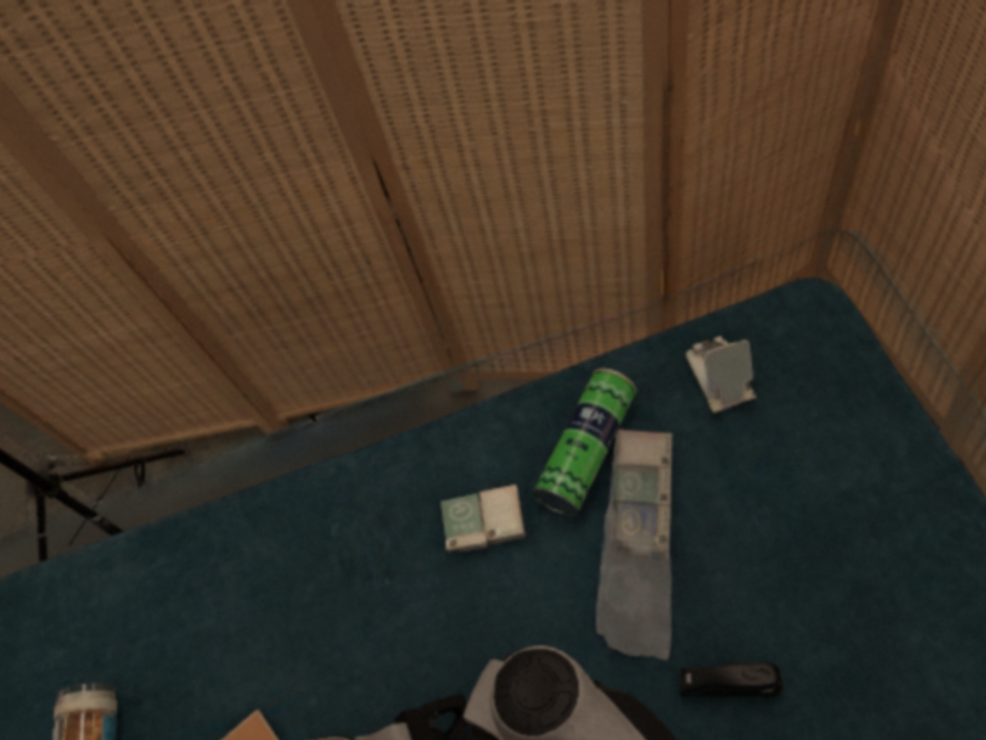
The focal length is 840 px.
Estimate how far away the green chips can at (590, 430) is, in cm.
116.2
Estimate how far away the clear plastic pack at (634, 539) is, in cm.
111.3
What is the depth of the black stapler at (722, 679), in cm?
95.6
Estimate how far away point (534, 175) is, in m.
1.468
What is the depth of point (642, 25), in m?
1.193
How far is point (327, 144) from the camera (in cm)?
141.2
